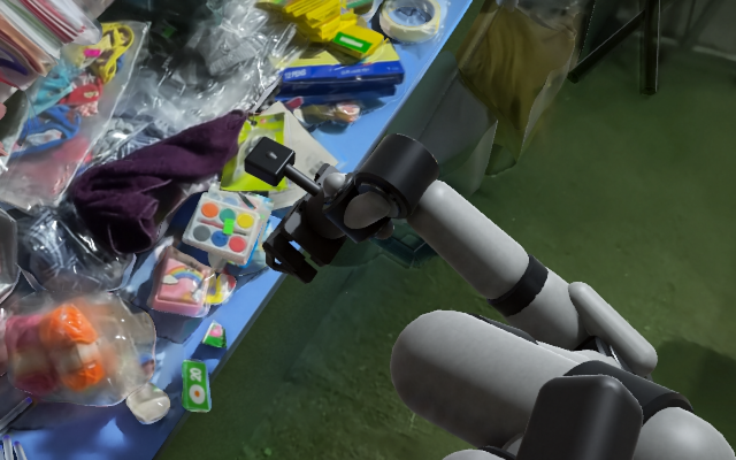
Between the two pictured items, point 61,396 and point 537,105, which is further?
point 537,105

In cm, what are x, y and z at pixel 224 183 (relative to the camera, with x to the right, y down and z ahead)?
(-20.1, -6.5, 119.2)

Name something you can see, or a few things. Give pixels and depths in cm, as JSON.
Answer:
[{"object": "pink rainbow case", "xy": [194, 284], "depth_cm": 111.9}, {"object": "crumpled plastic bag", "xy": [45, 262], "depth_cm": 107.0}, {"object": "long dark blue box", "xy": [369, 93], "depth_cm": 134.8}, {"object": "purple cloth", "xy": [122, 192], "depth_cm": 112.0}]

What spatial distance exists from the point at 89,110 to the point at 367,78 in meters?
0.431

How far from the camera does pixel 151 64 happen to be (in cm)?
127.8

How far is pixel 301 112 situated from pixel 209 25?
0.192 metres

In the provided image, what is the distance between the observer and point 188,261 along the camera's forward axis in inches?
44.63

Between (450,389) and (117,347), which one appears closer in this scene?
(450,389)

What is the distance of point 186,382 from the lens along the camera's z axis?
3.478ft

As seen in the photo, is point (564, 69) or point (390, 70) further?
point (564, 69)

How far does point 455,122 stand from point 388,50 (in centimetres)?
52.8

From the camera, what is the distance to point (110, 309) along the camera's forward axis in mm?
1092

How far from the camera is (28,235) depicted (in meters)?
1.073

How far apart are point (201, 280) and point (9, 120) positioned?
313 mm

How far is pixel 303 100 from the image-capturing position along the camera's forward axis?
1.318m

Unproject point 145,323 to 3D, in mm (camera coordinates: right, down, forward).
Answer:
(-293, 123, 1116)

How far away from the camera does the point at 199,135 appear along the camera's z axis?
47.49 inches

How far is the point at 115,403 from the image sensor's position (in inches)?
40.65
